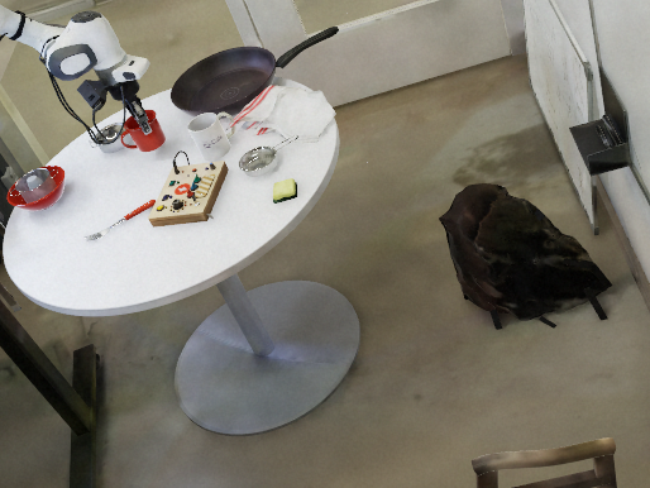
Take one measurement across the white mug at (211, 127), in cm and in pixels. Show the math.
True size ≈ 12.1 cm
Opposite edges: (204, 112), (225, 154)
Apparent size = sqrt((225 - 204)^2 + (154 - 112)^2) = 47 px
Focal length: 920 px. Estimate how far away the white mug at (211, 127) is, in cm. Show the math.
Depth = focal length * true size / apparent size = 920 * 12.1 / 47 = 236.9 cm
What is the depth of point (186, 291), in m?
2.06
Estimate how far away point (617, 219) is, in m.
2.77
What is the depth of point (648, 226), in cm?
233.1
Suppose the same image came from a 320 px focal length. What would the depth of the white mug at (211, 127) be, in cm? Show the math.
Depth = focal length * true size / apparent size = 320 * 12.1 / 47 = 82.4 cm
